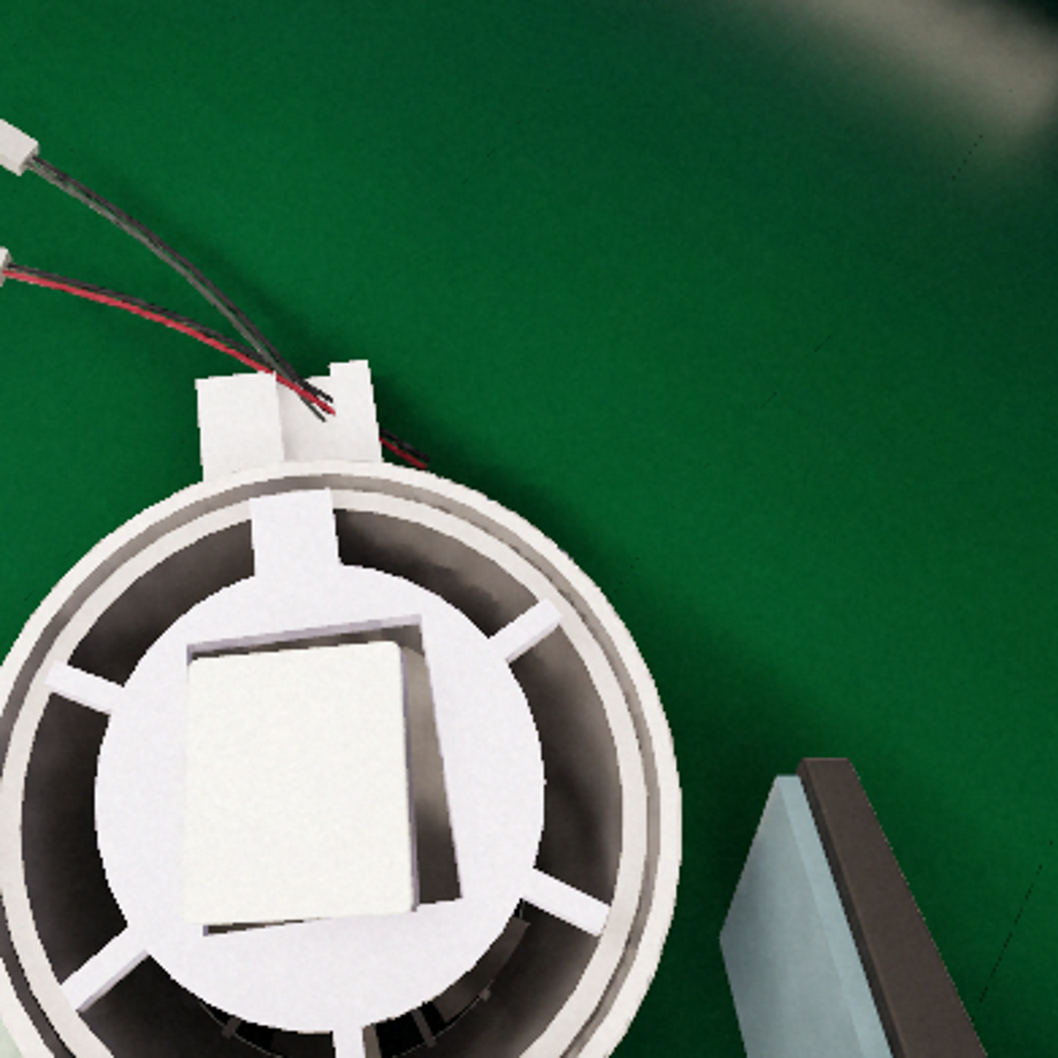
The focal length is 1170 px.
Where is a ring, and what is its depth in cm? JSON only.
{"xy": [301, 588], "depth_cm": 10.5}
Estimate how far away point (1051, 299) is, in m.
0.186
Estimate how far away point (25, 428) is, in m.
0.176
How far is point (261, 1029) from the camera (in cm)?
14.0
